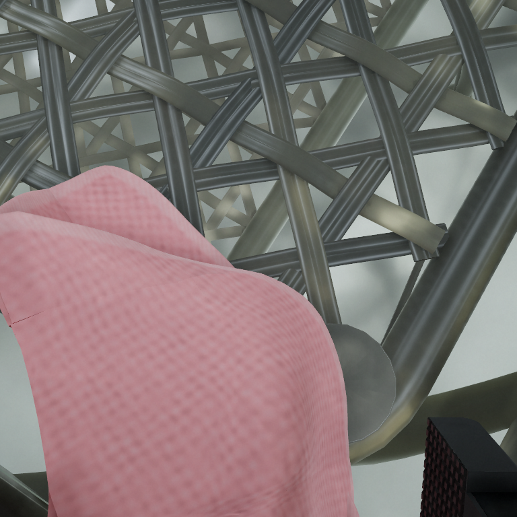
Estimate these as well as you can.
<question>Is the separation between the point at (79, 274) and the tool tip below 3.6 centimeters?</question>
<answer>no</answer>
<question>In the end effector's frame, what is the left/right and up/down move toward the pink cloth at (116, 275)?</question>
<answer>left 1.7 centimeters, up 2.2 centimeters</answer>
<question>How far off is the point at (148, 243) from the hand's fingertips?</question>
<answer>8.1 centimeters</answer>
